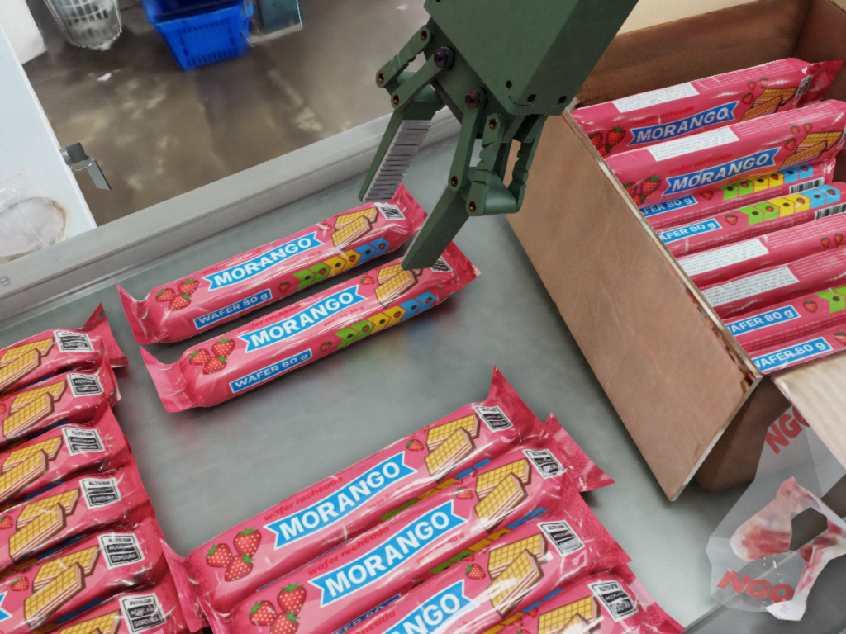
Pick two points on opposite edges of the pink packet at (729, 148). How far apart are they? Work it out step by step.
Physical size ≈ 4.4 cm
Edges: (724, 126), (738, 182)
Apparent size = √((738 - 724)² + (182 - 126)²) = 58 px
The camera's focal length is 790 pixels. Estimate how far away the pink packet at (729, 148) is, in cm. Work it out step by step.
Depth = focal length · physical size / apparent size = 790 · 4.4 / 58 = 59.9 cm
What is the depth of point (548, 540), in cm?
43.9
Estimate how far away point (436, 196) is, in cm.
66.7
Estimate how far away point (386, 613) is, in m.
0.418
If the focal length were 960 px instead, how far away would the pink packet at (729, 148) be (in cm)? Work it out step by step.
Depth = focal length · physical size / apparent size = 960 · 4.4 / 58 = 72.8 cm
